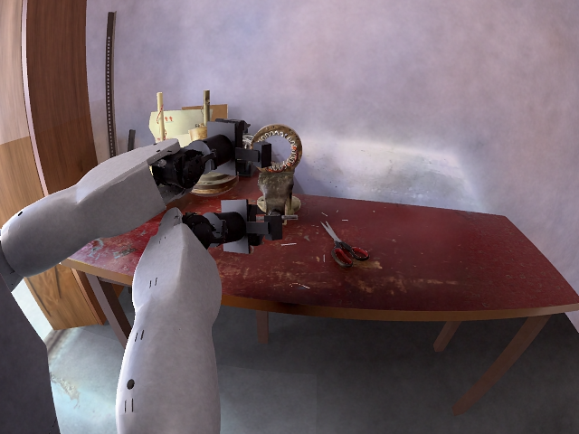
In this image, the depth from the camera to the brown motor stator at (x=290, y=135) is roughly 74.2 cm.
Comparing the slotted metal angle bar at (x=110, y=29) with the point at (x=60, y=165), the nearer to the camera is the point at (x=60, y=165).
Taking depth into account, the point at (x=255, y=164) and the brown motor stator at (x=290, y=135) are 28.2 cm apart.
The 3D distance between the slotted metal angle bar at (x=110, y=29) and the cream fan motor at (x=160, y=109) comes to 89.7 cm.
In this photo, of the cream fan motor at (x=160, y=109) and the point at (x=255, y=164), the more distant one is the cream fan motor at (x=160, y=109).
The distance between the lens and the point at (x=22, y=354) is 11.8 cm.
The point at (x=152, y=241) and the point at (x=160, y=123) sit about 77.3 cm from each other.
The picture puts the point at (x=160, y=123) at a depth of 96.1 cm.
